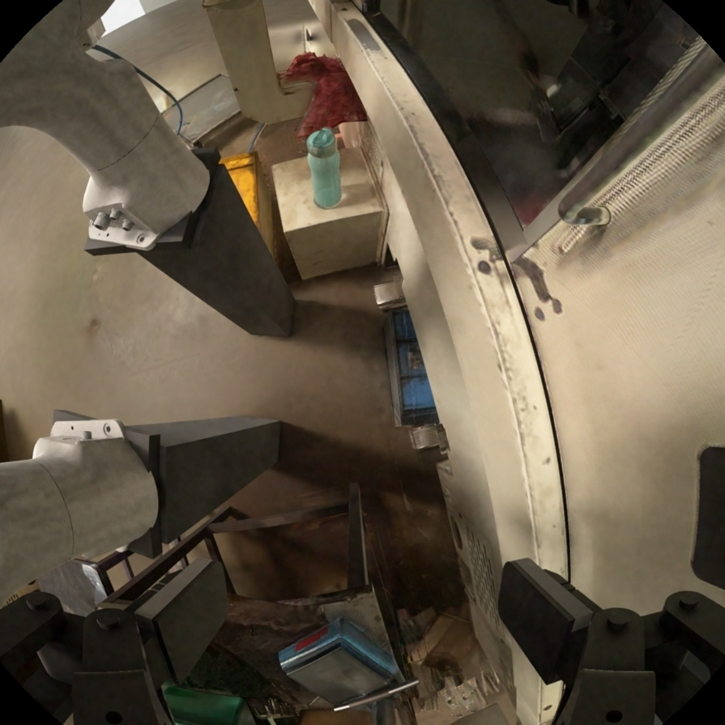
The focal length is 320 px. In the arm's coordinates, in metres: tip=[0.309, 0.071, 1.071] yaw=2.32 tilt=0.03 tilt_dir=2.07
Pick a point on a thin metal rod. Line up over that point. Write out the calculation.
Thin metal rod: at (399, 687)
Where the gripper would land: (353, 420)
Error right in the picture ~ 0.054 m
Error up in the picture ~ -0.328 m
Picture right, in the arm's axes = (cos(yaw), sin(yaw)) = (cos(2.32), sin(2.32)) = (-0.681, 0.732)
Picture up, in the arm's axes = (-sin(yaw), cos(yaw)) = (-0.732, -0.681)
Move = error right * picture right + error up * picture up = 0.054 * (-0.681, 0.732) + (-0.328) * (-0.732, -0.681) = (0.203, 0.263) m
Goal = tip + move = (0.309, 0.071) + (0.203, 0.263) = (0.512, 0.334) m
Length of the move = sqrt(0.203**2 + 0.263**2) = 0.332 m
Lined up to begin with (within 0.02 m)? 0.332 >= 0.02, so no
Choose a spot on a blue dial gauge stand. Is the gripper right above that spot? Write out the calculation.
Blue dial gauge stand: at (340, 677)
Where the gripper would land: (353, 420)
Error right in the picture ~ -0.023 m
Error up in the picture ~ -0.309 m
Picture right, in the arm's axes = (cos(yaw), sin(yaw)) = (cos(2.32), sin(2.32)) = (-0.681, 0.732)
Picture up, in the arm's axes = (-sin(yaw), cos(yaw)) = (-0.732, -0.681)
Move = error right * picture right + error up * picture up = -0.023 * (-0.681, 0.732) + (-0.309) * (-0.732, -0.681) = (0.242, 0.194) m
Goal = tip + move = (0.309, 0.071) + (0.242, 0.194) = (0.551, 0.265) m
Length of the move = sqrt(0.242**2 + 0.194**2) = 0.310 m
Lined up (within 0.02 m)? 0.310 >= 0.02, so no
